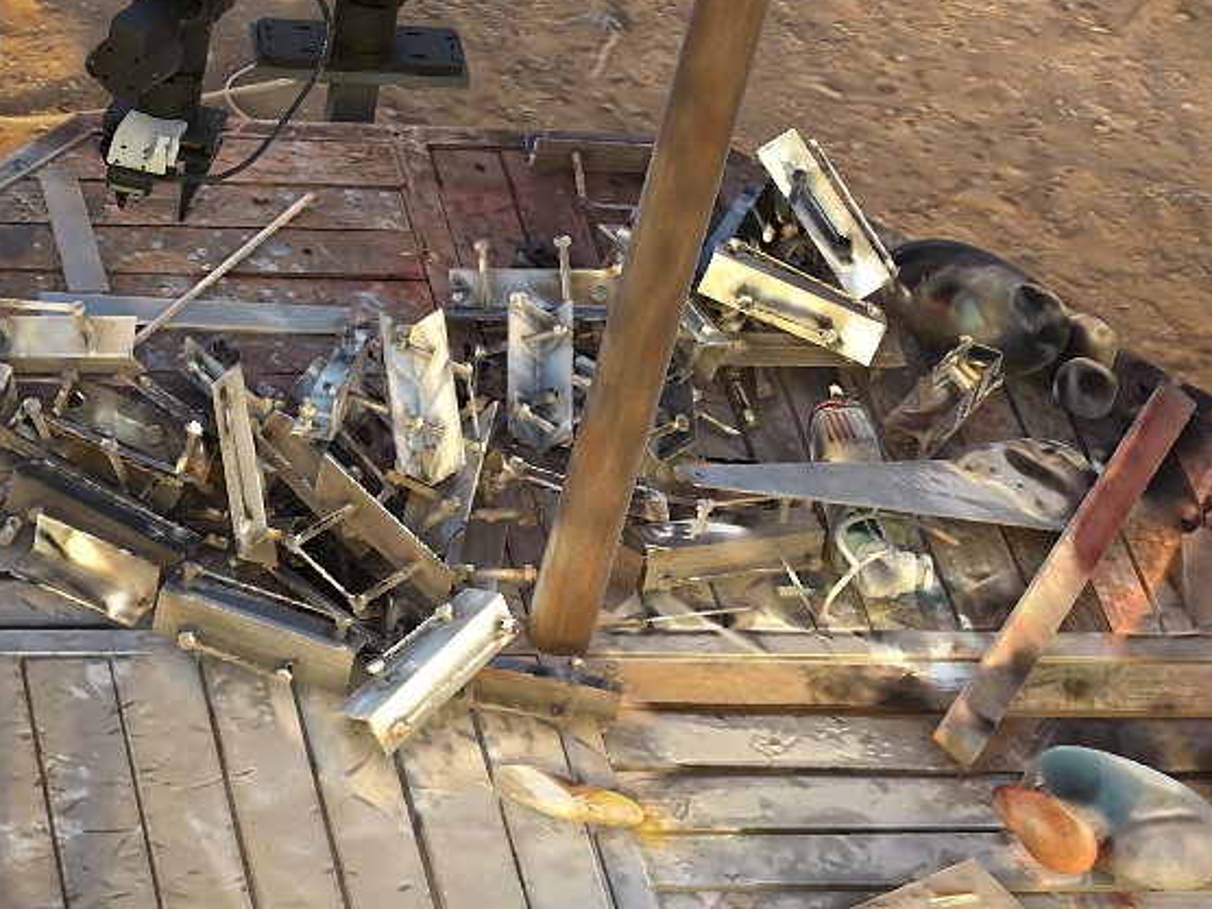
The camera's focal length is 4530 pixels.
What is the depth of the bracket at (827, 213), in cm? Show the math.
Actual size ≈ 17.2 cm
Edge pixels: (777, 137), (878, 289)
Size in the image = √((878 − 777)² + (289 − 137)²) = 182 px
Distance from the camera = focal length × actual size / size in the image = 4530 × 17.2 / 182 = 428.1 cm
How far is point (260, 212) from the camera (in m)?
4.19
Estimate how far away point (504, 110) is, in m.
5.67
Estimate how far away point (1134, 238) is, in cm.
567.6
